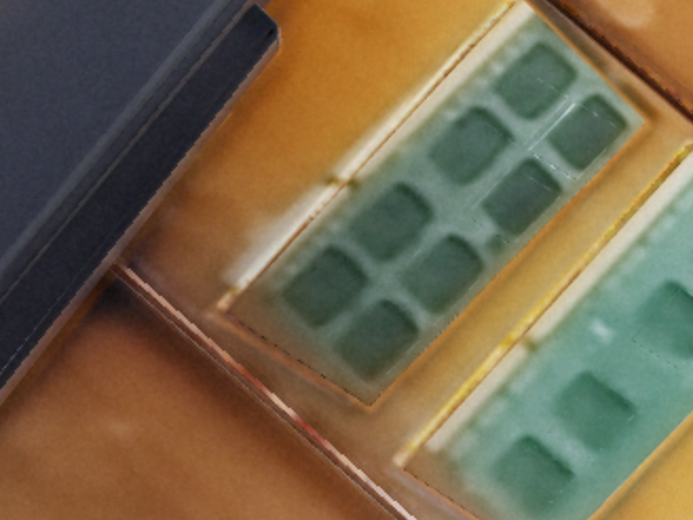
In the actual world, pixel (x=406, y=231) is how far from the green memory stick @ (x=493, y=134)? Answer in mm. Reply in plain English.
Between pixel (x=406, y=231) and the green memory stick @ (x=493, y=134), the distance is 21 mm.
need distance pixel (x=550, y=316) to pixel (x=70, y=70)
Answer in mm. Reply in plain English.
Going straight from pixel (x=550, y=316) to pixel (x=70, y=70) covers 86 mm.
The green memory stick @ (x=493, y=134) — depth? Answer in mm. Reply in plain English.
Relative to the camera, the green memory stick @ (x=493, y=134) sits at a depth of 593 mm.
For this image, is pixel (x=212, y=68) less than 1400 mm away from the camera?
Yes
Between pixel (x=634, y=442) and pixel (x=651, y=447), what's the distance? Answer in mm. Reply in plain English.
A straight line from pixel (x=634, y=442) to pixel (x=651, y=447) would be 3 mm long.
